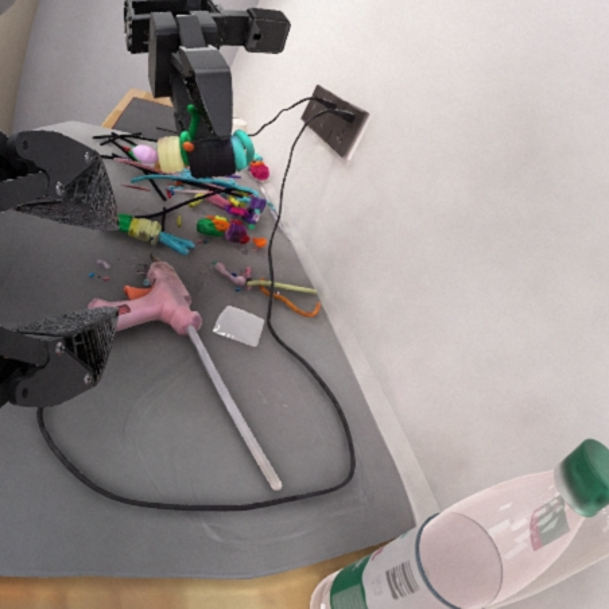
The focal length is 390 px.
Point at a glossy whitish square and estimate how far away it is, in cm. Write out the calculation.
Pixel: (249, 330)
Endpoints: (218, 317), (261, 333)
Size in the image = √((261 - 218)² + (333 - 317)²) = 46 px
Real size ≈ 5.0 cm
Depth = focal length × real size / size in the image = 390 × 5.0 / 46 = 42.4 cm
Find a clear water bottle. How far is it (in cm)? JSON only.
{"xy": [501, 519], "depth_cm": 12.8}
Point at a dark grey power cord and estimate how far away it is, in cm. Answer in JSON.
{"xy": [81, 477], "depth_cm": 21.9}
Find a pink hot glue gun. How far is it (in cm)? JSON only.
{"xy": [174, 305], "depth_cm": 37.4}
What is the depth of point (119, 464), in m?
0.245
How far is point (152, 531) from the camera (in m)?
0.218
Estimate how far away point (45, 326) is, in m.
0.133
